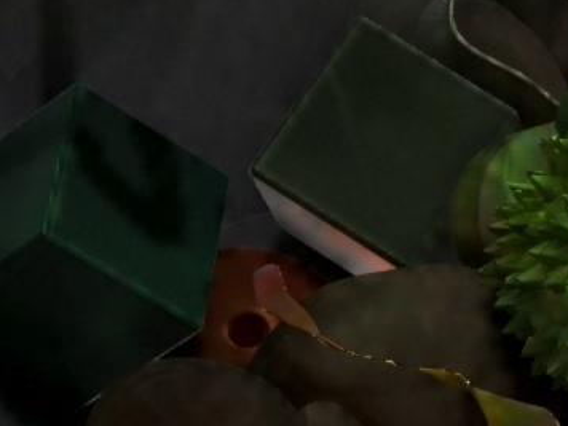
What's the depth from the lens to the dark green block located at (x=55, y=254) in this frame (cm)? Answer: 53.8 centimeters
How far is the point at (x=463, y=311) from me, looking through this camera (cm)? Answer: 53.3 centimeters
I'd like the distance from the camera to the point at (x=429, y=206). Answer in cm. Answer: 56.0 centimeters
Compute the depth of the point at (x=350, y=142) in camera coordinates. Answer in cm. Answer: 56.4 centimeters
